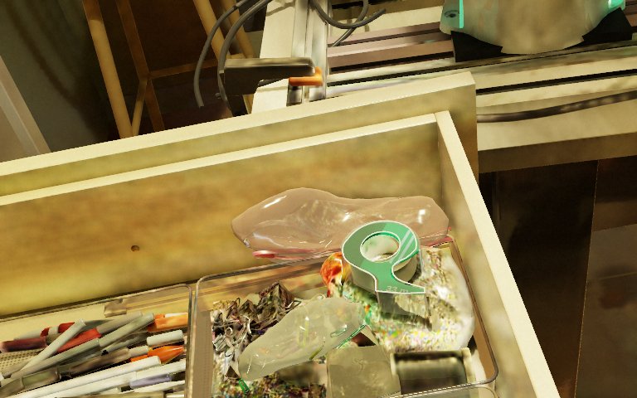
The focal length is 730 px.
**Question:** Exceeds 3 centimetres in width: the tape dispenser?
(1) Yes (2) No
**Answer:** 1

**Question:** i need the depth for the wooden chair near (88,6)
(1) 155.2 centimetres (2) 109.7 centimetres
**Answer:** 1

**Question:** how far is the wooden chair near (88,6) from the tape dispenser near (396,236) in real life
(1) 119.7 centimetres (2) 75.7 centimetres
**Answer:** 1

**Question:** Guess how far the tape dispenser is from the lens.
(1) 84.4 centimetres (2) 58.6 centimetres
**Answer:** 2

